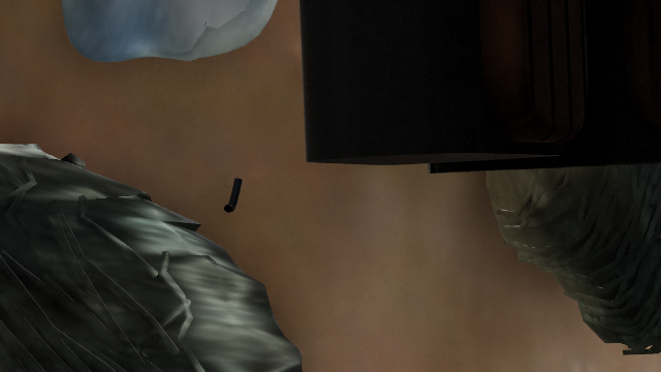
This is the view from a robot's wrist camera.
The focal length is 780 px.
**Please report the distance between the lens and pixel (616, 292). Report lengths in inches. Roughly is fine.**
7

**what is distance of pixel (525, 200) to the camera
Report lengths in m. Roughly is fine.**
0.18

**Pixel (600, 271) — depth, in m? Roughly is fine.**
0.17

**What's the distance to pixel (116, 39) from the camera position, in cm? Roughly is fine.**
16

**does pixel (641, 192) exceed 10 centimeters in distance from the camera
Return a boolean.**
True

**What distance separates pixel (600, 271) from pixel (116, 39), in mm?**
114

